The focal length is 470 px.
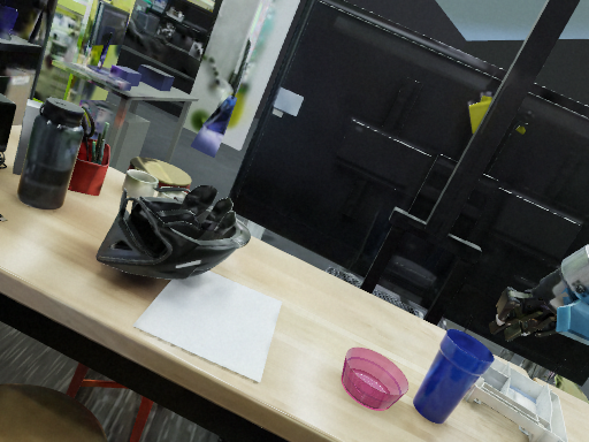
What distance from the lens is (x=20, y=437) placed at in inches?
33.05

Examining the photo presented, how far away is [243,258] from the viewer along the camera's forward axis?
112.7 centimetres

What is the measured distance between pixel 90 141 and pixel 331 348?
72.4 centimetres

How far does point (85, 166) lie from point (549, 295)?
95.2cm

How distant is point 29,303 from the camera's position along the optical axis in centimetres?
73.1

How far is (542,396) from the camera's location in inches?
41.04

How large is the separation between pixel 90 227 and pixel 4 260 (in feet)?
0.728

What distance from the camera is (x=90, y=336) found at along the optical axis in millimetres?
725

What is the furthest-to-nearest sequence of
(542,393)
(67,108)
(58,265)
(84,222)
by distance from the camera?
(542,393)
(84,222)
(67,108)
(58,265)

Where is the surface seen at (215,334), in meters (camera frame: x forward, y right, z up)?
(0.798, -0.133, -0.191)

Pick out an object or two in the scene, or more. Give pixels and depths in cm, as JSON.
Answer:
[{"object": "black bike helmet", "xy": [181, 228], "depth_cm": 96.3}, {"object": "blue cup", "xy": [461, 356], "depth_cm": 78.1}, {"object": "dark water bottle", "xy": [60, 150], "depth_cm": 90.0}, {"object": "pink bowl", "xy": [383, 378], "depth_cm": 86.6}]

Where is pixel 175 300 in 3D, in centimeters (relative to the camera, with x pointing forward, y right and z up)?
(84.0, -21.1, -14.2)

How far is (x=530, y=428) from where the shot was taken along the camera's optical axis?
89.8cm

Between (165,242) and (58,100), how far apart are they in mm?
387

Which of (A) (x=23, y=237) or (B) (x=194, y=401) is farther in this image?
(A) (x=23, y=237)

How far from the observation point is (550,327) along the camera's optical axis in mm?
808

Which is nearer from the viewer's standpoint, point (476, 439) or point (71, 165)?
point (476, 439)

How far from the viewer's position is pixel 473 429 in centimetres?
86.3
